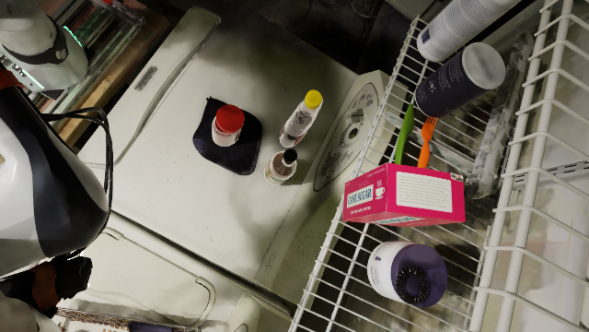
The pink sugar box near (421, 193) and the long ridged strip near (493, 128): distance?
Approx. 0.349 m
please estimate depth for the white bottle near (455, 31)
Approx. 0.584 m
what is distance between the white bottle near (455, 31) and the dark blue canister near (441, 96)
Approx. 0.123 m
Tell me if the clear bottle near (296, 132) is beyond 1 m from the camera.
No
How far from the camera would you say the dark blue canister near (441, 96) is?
Approx. 0.576 m
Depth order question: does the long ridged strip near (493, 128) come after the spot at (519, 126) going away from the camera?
Yes
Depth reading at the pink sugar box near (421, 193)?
Approx. 0.429 m
